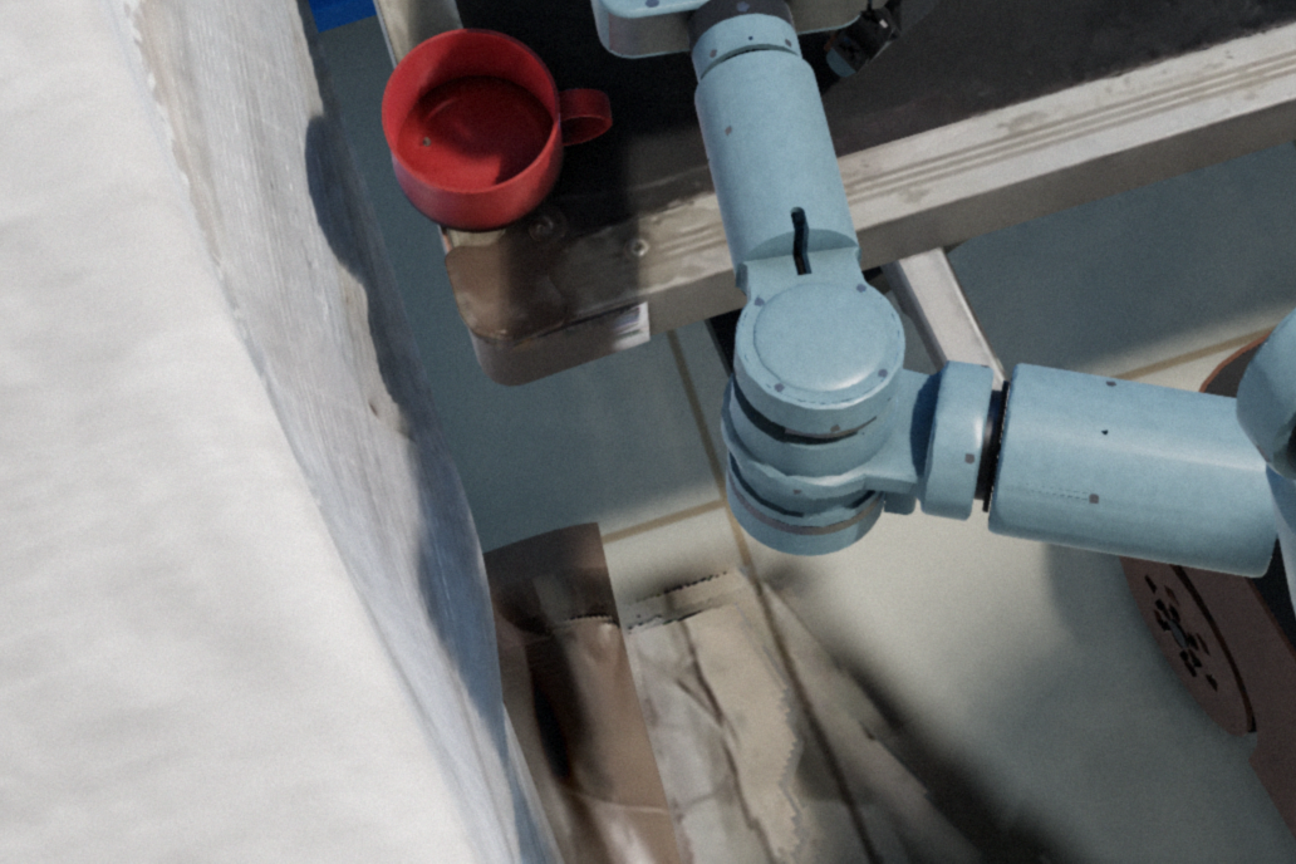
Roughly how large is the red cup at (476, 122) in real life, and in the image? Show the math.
Physical size ≈ 8.6 cm
Endpoints: (403, 57), (553, 189)
Apparent size = √((553 − 403)² + (189 − 57)²) = 200 px
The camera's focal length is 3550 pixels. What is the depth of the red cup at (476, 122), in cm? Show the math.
Distance = focal length × physical size ÷ apparent size = 3550 × 8.6 ÷ 200 = 152.7 cm
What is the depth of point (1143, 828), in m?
2.168
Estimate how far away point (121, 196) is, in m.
1.036
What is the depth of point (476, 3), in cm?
155.9
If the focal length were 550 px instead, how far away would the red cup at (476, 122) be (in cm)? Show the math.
Distance = focal length × physical size ÷ apparent size = 550 × 8.6 ÷ 200 = 23.6 cm
